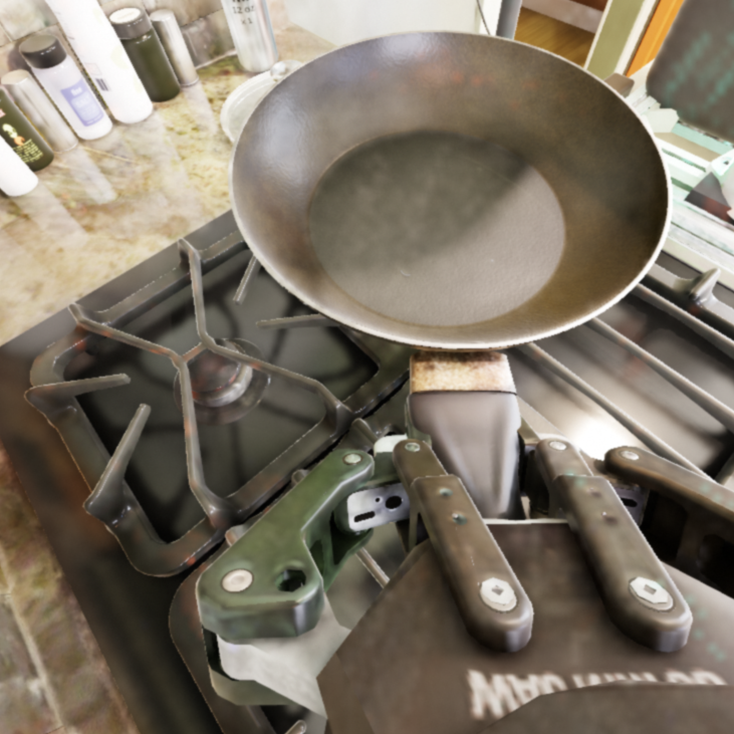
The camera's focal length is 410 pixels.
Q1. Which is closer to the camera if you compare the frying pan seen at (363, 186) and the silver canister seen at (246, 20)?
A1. The frying pan

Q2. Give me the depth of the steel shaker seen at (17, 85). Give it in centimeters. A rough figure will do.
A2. ~46 centimeters

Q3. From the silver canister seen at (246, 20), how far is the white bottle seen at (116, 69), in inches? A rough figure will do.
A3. ~7 inches

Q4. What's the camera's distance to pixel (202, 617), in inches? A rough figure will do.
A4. ~3 inches

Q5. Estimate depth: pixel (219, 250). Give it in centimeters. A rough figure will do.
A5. ~39 centimeters

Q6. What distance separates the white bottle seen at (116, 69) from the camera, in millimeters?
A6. ~492 millimeters

